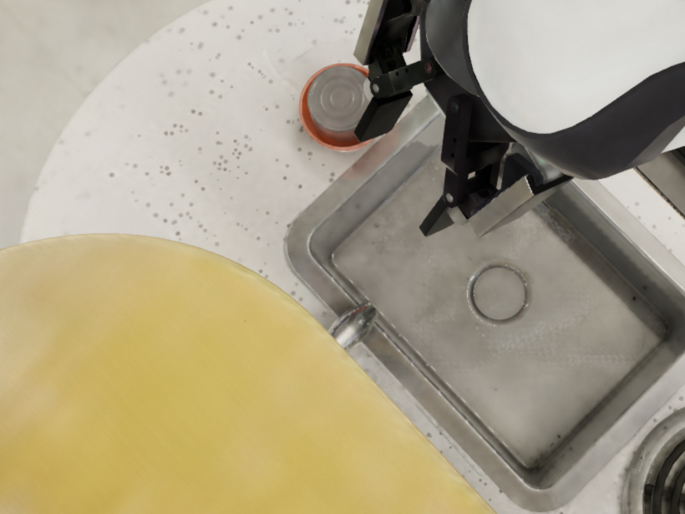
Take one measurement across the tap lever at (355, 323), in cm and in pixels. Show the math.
True span ≈ 2.1 cm
Opposite edges: (344, 312), (367, 335)
Apparent span = √((367 - 344)² + (335 - 312)²) = 33 px
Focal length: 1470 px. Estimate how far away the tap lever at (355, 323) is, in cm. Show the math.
Distance from the camera = focal length × true span / apparent span = 1470 × 2.1 / 33 = 93.5 cm
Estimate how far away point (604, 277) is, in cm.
104.0
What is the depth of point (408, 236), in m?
1.047
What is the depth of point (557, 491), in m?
0.938
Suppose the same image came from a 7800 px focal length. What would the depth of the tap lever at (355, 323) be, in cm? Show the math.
Distance from the camera = focal length × true span / apparent span = 7800 × 2.1 / 33 = 496.4 cm
